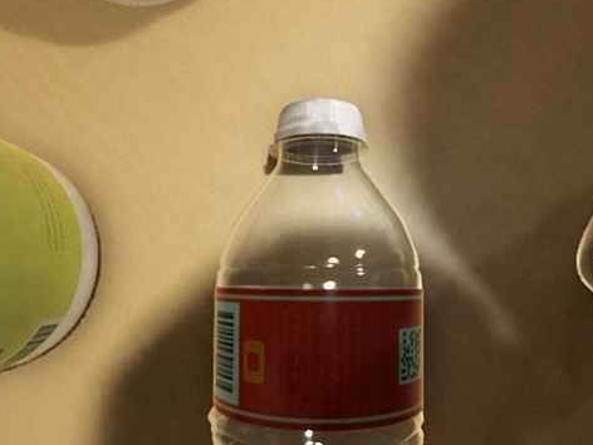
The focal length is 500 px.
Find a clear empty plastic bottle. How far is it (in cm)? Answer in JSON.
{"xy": [336, 314], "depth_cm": 12.8}
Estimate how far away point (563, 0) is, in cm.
19.5
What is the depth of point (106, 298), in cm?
19.6
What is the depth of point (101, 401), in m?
0.19
